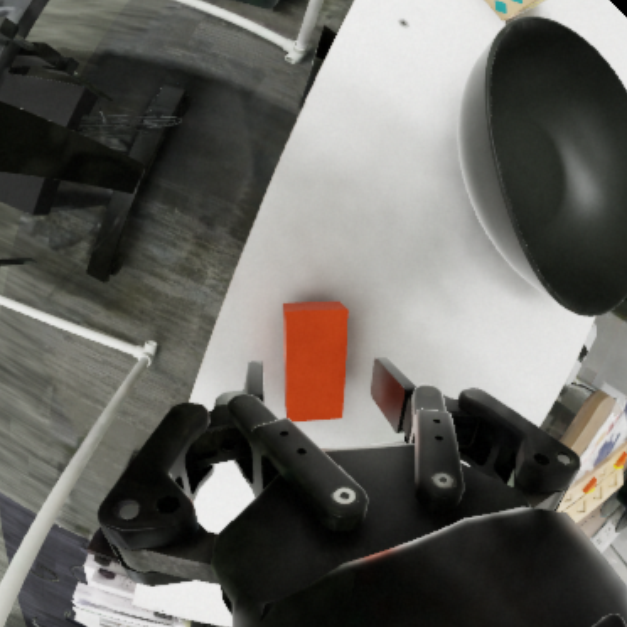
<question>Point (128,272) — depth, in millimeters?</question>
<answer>945</answer>
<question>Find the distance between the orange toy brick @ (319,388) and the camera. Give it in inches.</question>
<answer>7.0</answer>
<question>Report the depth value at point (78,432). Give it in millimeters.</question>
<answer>1047</answer>
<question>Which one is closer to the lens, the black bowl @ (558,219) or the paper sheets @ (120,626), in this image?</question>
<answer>black bowl</answer>
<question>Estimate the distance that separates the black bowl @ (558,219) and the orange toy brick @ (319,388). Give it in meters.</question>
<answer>0.215</answer>
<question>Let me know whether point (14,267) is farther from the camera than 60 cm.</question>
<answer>yes</answer>
